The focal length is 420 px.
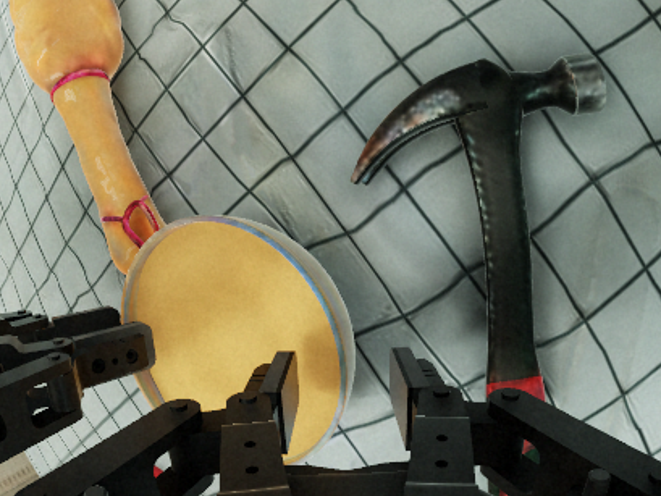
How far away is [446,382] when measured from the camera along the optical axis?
0.618 ft

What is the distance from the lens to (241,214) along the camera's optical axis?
216 mm

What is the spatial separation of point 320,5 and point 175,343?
18.1cm

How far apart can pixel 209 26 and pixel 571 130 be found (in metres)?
0.195

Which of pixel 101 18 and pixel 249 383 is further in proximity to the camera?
pixel 101 18

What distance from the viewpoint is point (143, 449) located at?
8.0 cm

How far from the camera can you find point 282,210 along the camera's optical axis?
0.207 metres

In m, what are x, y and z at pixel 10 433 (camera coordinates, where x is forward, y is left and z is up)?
(0.099, 0.104, -0.059)

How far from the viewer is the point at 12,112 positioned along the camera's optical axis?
295mm

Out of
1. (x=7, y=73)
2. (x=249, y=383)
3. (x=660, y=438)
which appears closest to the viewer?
(x=249, y=383)

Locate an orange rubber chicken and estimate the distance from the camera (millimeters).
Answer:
(81, 47), 201 millimeters

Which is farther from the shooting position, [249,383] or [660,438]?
[660,438]

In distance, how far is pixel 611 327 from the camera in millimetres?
157

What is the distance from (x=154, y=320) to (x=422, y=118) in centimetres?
15.2

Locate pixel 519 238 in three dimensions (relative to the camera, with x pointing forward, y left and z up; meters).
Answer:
(0.150, -0.072, 0.004)

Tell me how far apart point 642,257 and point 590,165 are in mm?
47

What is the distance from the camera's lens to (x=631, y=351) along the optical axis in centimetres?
15.4

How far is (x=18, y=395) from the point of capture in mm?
104
